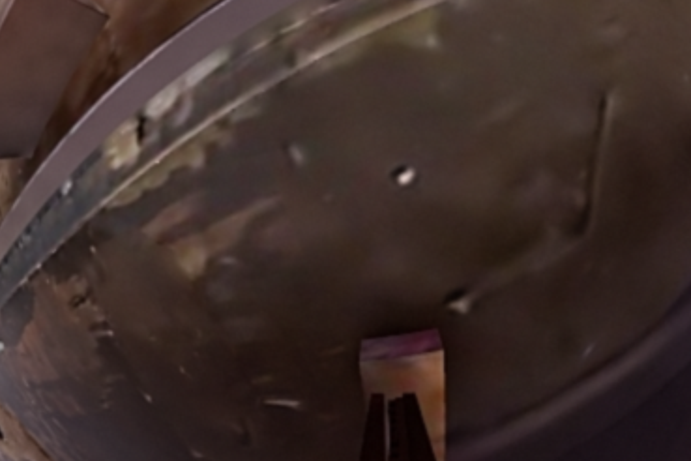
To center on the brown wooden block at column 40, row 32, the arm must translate left.
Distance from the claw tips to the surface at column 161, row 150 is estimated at one hundred fifty-nine millimetres.
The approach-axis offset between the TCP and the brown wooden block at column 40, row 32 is six millimetres.
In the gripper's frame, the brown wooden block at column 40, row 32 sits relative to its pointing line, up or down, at one hundred fifty-one millimetres up.
